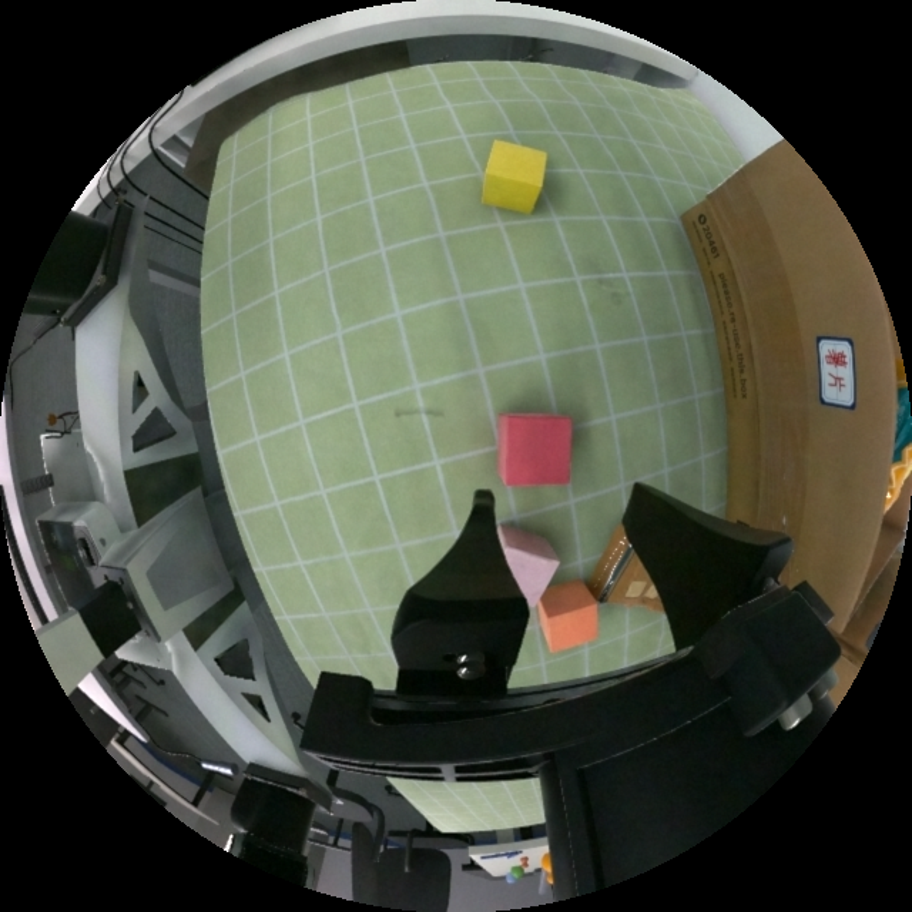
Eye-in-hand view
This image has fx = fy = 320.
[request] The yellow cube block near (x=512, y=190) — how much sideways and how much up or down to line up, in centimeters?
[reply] Left by 0.7 centimeters / up by 15.7 centimeters.
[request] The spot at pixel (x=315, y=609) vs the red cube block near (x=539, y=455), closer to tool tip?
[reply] The red cube block near (x=539, y=455).
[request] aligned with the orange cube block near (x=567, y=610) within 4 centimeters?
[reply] No.
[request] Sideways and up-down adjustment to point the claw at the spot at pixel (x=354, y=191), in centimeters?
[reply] Left by 11.4 centimeters / up by 17.3 centimeters.
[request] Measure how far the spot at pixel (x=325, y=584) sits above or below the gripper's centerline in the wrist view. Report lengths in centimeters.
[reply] Down by 10.6 centimeters.
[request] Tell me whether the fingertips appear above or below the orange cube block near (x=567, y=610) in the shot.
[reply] Above.
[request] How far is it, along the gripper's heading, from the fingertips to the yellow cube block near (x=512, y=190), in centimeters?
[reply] About 9.6 centimeters.
